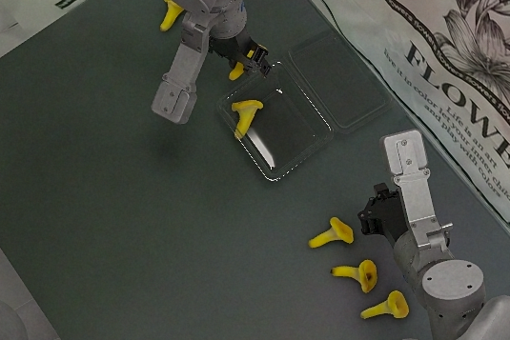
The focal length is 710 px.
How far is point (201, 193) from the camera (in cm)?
107.0
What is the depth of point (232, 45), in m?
0.926
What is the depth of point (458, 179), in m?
1.076
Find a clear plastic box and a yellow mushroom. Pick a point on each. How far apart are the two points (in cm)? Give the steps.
Clear plastic box: at (314, 88), depth ≈ 108.9 cm
Yellow mushroom: at (335, 233), depth ≈ 103.3 cm
Gap across the image ≈ 22.5 cm
Depth gap = 108.9 - 103.3 = 5.6 cm
Distance = √(gap across the image² + depth gap²) = √(22.5² + 5.6²) = 23.2 cm
